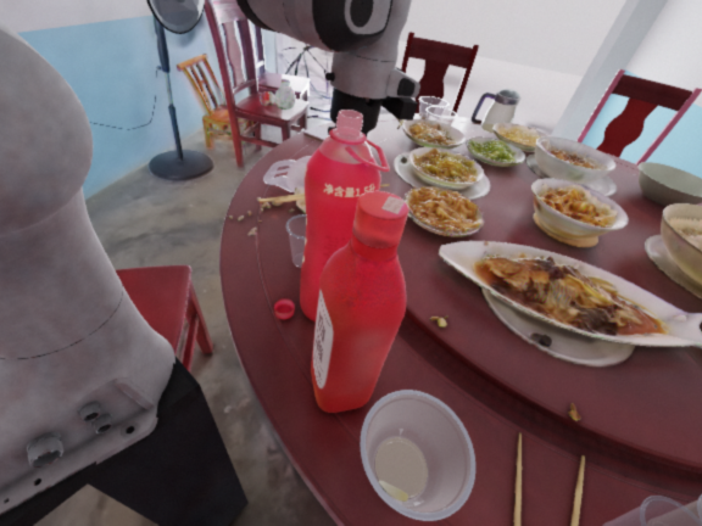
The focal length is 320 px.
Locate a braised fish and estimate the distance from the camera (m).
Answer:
(579, 297), 0.547 m

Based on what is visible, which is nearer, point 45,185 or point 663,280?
point 45,185

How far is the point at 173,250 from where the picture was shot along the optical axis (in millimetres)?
1628

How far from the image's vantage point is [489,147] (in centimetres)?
100.9

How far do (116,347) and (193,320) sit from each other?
2.681 ft

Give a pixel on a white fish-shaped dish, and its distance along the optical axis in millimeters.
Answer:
(687,335), 524 millimeters

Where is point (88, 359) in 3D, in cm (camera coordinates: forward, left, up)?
(29.2, 24.0, -8.8)

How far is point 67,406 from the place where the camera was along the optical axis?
29.2 centimetres

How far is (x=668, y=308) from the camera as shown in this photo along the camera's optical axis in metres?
0.56

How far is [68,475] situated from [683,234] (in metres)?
1.15

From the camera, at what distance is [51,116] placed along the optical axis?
5.60 inches

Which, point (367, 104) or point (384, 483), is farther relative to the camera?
point (367, 104)

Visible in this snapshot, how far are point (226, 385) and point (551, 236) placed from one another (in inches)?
44.70

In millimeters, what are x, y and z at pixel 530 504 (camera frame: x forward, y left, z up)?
(372, -208, -280)

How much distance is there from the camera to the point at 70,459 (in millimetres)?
321

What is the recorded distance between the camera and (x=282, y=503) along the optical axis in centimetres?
94.5

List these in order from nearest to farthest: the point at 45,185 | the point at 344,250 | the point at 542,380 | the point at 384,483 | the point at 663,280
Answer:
the point at 45,185, the point at 344,250, the point at 384,483, the point at 542,380, the point at 663,280

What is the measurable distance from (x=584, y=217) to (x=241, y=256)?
0.72m

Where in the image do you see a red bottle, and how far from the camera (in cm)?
(346,352), 31.1 cm

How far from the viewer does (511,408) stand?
0.45m

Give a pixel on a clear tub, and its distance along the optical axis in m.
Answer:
(413, 426), 0.400 m

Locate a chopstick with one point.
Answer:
(519,480)

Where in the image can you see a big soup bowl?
(692, 238)
